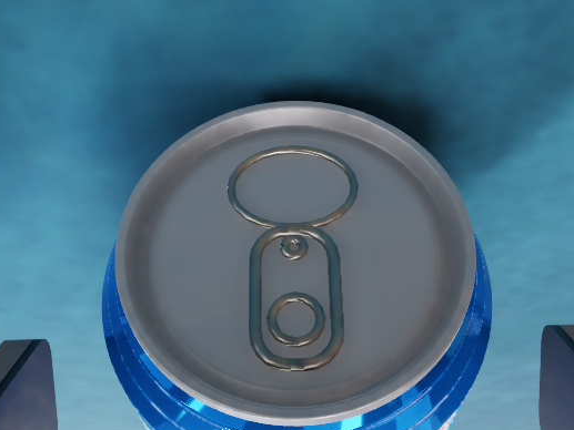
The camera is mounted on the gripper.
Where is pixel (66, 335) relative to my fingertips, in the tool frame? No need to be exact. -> left 7 centimeters / down 3 centimeters / forward 9 centimeters
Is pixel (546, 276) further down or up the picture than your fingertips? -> up
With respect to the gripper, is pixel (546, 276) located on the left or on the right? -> right
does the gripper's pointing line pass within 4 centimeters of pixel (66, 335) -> no
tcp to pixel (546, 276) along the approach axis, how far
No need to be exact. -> 6 centimeters
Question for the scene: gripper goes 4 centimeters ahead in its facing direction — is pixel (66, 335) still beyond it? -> yes
